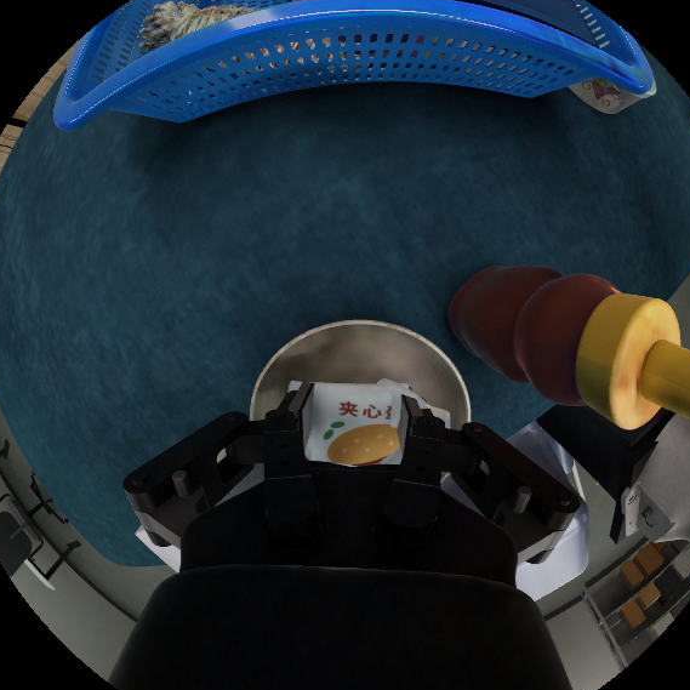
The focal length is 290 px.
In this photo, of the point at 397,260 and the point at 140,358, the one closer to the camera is the point at 397,260.
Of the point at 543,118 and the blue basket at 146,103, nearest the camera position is the blue basket at 146,103.
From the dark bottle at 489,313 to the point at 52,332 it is 40.6 cm.
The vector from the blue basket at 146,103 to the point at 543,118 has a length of 28.0 cm.
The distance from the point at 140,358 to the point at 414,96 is 29.5 cm.
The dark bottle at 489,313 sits 11.9 cm from the camera.
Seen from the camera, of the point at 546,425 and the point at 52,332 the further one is the point at 546,425.
